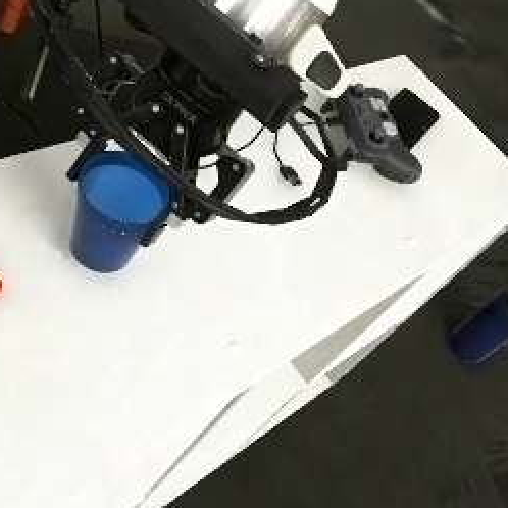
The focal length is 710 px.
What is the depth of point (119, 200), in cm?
61.9
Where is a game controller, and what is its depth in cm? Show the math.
Location: (372, 103)
Edges: (343, 151), (395, 126)
Apparent size = √((395 - 343)² + (151 - 126)²) = 58 px
Real size ≈ 7.3 cm
Depth = focal length × real size / apparent size = 710 × 7.3 / 58 = 89.4 cm
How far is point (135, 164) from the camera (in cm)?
59.1
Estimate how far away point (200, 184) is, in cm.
74.1
